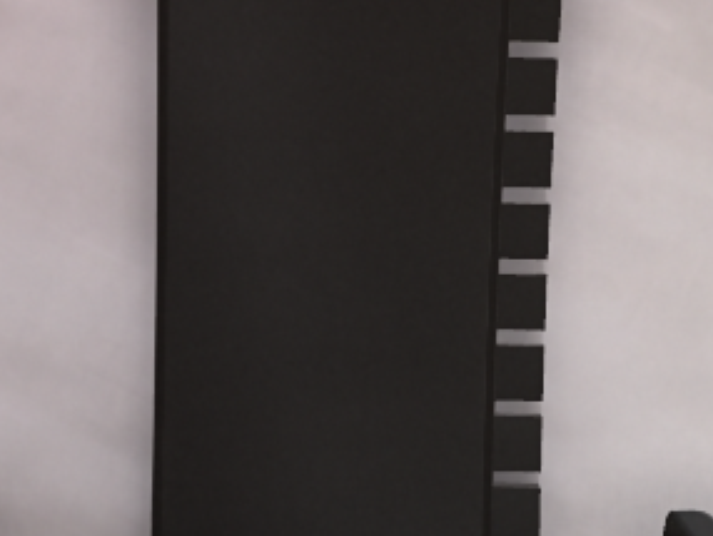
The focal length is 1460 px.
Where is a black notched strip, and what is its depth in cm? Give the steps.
Pixel: (297, 365)
Edge pixels: (154, 277), (545, 282)
Span in pixels = sqrt((545 - 154)^2 + (282 - 277)^2) = 391 px
True span: about 3.3 cm
Depth = focal length * true span / span in pixels = 1460 * 3.3 / 391 = 12.3 cm
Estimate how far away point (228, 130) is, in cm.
12.3
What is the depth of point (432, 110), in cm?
12.2
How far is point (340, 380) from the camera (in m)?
0.12
